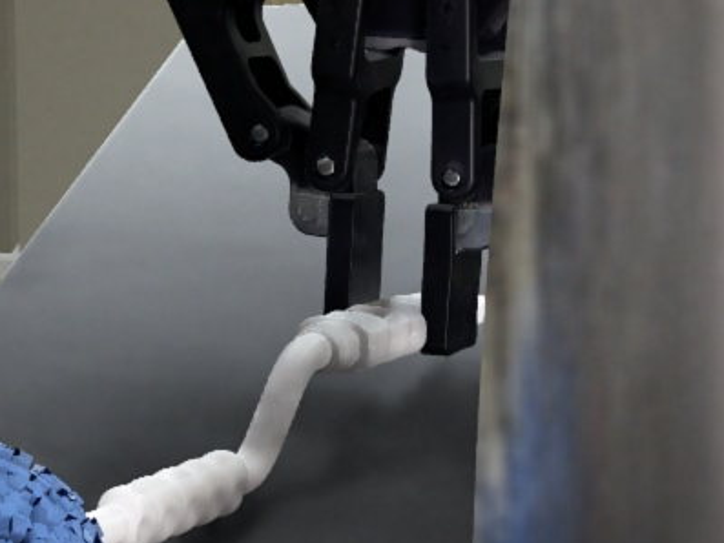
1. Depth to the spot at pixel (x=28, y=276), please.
94.4 centimeters
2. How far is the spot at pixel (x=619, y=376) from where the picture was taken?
50.1 centimeters
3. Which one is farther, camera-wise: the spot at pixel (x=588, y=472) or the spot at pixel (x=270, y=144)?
The spot at pixel (x=270, y=144)
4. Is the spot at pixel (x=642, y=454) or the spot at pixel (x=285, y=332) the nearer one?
The spot at pixel (x=642, y=454)
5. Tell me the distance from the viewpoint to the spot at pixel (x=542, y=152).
50.8 centimeters
